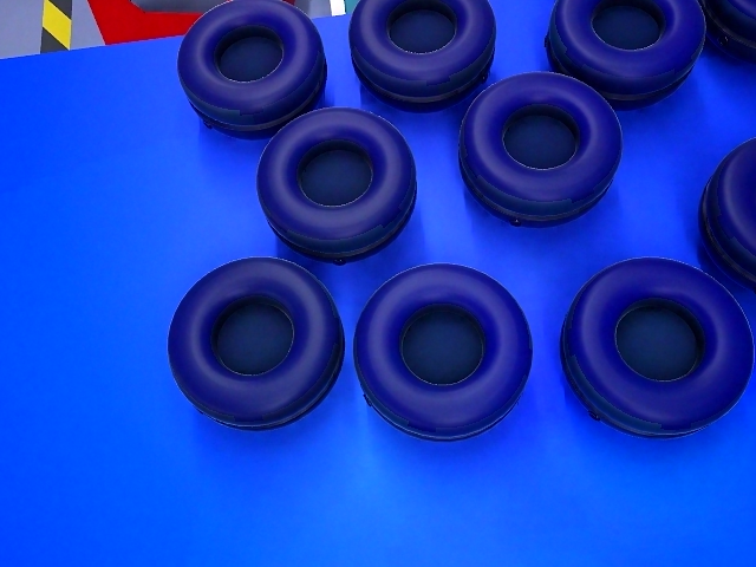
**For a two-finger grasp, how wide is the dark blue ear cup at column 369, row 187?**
7.9 cm.

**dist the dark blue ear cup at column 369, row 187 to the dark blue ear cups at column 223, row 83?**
10.0 cm.

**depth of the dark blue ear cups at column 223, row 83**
39.4 cm.

